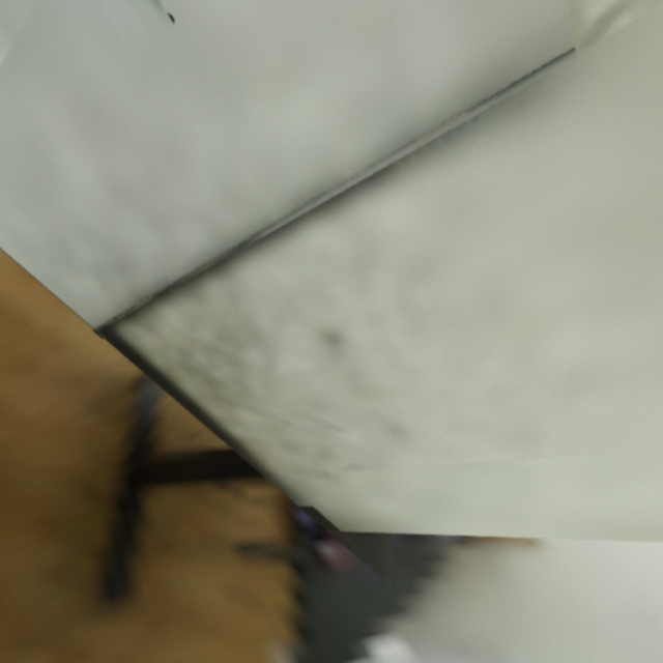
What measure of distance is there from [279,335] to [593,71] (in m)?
1.095

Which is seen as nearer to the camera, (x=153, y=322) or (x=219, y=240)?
(x=219, y=240)

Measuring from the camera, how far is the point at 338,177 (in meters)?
0.805

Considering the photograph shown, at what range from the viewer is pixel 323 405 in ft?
4.742

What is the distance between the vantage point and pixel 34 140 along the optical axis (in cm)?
92.2

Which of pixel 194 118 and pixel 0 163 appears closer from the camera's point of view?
pixel 194 118

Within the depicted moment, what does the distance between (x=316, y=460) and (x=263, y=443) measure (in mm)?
334

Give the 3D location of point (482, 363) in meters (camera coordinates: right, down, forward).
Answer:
(0.547, 0.115, 1.087)

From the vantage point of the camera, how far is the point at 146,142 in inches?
33.65

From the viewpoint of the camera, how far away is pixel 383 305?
3.356 feet

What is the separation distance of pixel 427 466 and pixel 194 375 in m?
1.302

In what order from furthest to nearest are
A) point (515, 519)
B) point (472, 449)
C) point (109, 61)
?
point (515, 519) > point (472, 449) > point (109, 61)

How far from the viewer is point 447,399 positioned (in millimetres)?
1240

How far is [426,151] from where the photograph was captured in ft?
2.388

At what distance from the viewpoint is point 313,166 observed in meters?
0.801

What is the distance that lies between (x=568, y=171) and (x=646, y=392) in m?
0.841

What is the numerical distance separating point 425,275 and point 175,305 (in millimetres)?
986

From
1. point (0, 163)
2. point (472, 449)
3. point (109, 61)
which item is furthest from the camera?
point (472, 449)

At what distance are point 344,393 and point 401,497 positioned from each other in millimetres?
985

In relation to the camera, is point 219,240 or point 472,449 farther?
point 472,449

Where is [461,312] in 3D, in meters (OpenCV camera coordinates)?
(0.424, -0.063, 0.977)

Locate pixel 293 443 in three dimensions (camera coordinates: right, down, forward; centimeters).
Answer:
(-21.9, 65.1, 173.3)

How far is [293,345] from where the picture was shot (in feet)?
4.053
